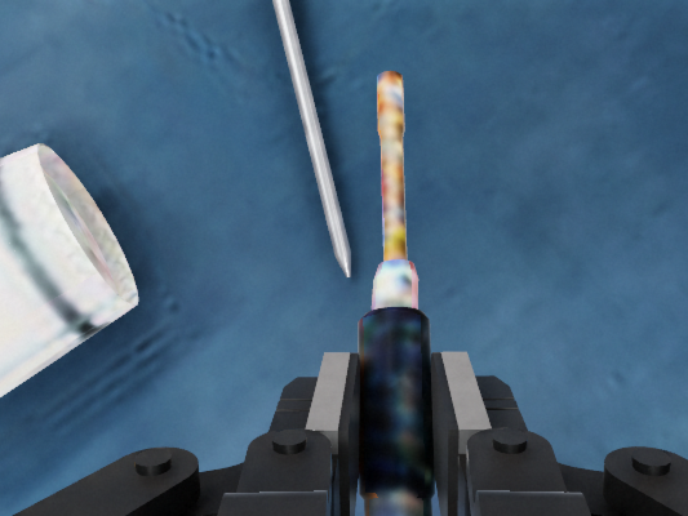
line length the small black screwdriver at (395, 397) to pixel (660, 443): 4.6 in.
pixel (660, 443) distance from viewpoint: 9.1 in.
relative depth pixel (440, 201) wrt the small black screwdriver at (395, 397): 3.7 in.
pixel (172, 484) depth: 4.2 in.
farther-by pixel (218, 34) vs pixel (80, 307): 1.8 in.
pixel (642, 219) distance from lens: 9.4 in.
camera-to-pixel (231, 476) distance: 4.6 in.
